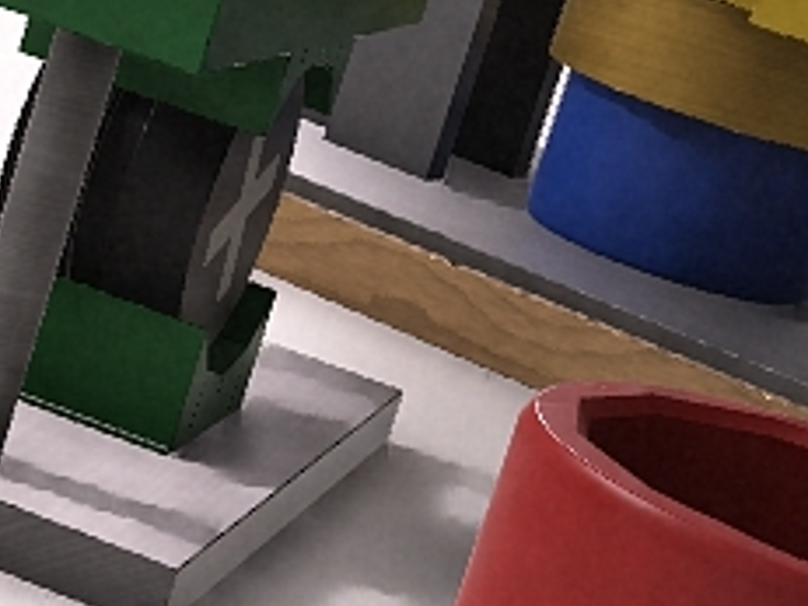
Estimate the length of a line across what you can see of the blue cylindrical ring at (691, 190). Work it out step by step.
Actual span: about 3.3 cm
Opposite edges: (663, 279), (713, 122)
Span in the image = sqrt((713 - 663)^2 + (279 - 122)^2) = 165 px
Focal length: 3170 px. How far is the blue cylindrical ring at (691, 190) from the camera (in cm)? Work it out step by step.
Distance from the camera = focal length * actual span / span in the image = 3170 * 3.3 / 165 = 63.4 cm
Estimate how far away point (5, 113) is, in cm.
71.5
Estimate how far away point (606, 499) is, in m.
0.27
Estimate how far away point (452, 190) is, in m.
0.66
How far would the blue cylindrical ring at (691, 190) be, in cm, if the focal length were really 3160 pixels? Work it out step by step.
Distance from the camera = focal length * actual span / span in the image = 3160 * 3.3 / 165 = 63.2 cm
